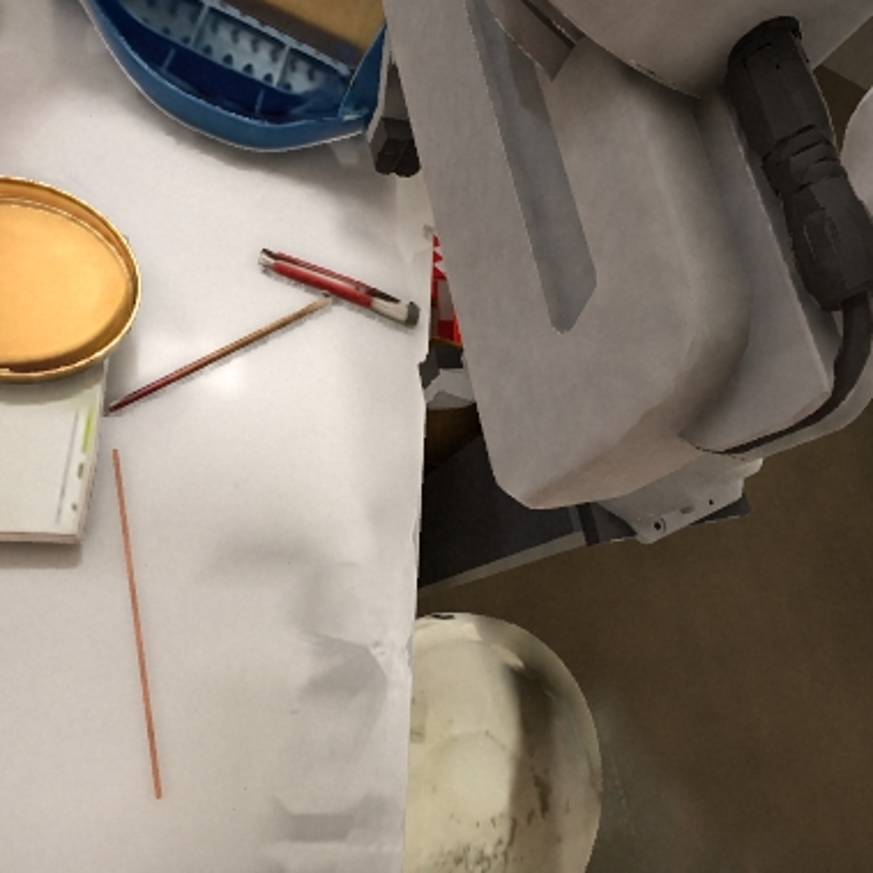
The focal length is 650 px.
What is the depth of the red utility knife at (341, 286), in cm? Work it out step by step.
Physical size ≈ 14.2 cm
Edges: (260, 254), (419, 318)
Apparent size = sqrt((419 - 260)^2 + (318 - 254)^2) = 171 px
Distance = focal length * physical size / apparent size = 650 * 14.2 / 171 = 54.0 cm
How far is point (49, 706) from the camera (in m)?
0.393
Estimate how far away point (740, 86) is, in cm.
10.3
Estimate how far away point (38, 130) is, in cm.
49.7
